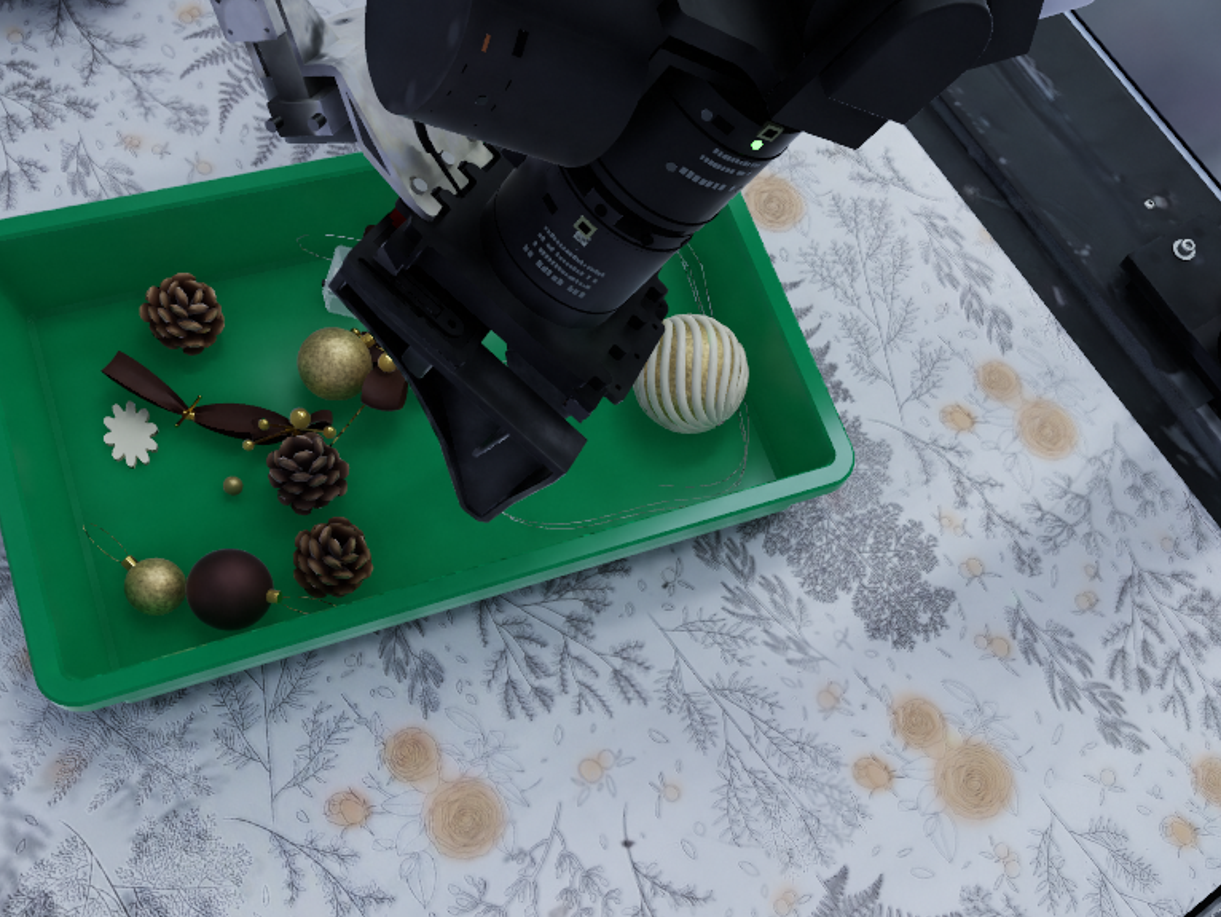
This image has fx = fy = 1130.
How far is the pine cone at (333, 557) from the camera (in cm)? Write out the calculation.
Real size ≈ 3.8 cm
Edge pixels: (293, 573), (366, 546)
Size in the image = sqrt((366 - 293)^2 + (573 - 546)^2) = 78 px
Distance = focal length * real size / size in the image = 1130 * 3.8 / 78 = 55.1 cm
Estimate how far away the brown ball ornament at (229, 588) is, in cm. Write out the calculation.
Real size ≈ 3.9 cm
Edge pixels: (192, 611), (266, 567)
Size in the image = sqrt((266 - 192)^2 + (611 - 567)^2) = 86 px
Distance = focal length * real size / size in the image = 1130 * 3.9 / 86 = 51.2 cm
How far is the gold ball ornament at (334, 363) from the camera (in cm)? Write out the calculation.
Real size ≈ 3.7 cm
Edge pixels: (332, 399), (337, 327)
Size in the image = sqrt((337 - 332)^2 + (399 - 327)^2) = 72 px
Distance = focal length * real size / size in the image = 1130 * 3.7 / 72 = 58.1 cm
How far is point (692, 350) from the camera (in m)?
0.582
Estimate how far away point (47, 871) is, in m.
0.516
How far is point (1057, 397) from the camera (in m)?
0.685
